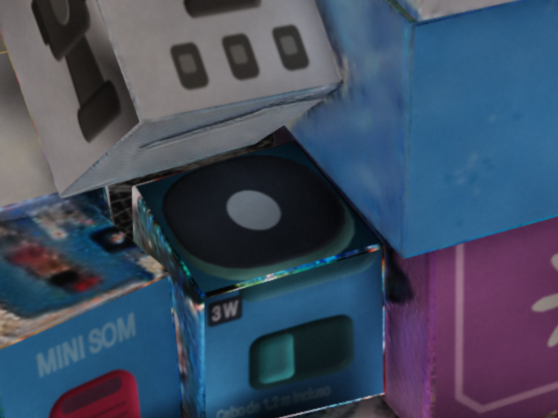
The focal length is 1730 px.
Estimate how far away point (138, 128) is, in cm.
54.1
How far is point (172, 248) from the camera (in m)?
0.60
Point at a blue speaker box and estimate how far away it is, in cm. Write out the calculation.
Pixel: (243, 233)
Opposite edges: (234, 157), (307, 412)
Span in the image = sqrt((307 - 234)**2 + (412 - 157)**2) = 265 px
True span ~ 9.8 cm
Distance = focal length * true span / span in the image = 1730 * 9.8 / 265 = 64.0 cm
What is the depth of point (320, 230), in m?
0.60
